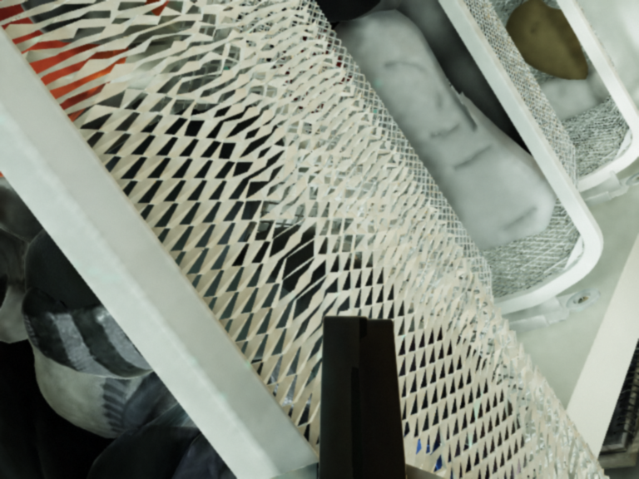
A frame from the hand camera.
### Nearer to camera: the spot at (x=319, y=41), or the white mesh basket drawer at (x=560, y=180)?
spot at (x=319, y=41)

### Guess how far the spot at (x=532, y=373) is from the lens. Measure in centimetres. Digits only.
23.6

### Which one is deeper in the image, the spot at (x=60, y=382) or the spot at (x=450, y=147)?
spot at (x=450, y=147)

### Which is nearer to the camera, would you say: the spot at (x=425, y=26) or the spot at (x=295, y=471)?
spot at (x=295, y=471)

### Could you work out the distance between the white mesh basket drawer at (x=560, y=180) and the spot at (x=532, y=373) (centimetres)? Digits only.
28.2

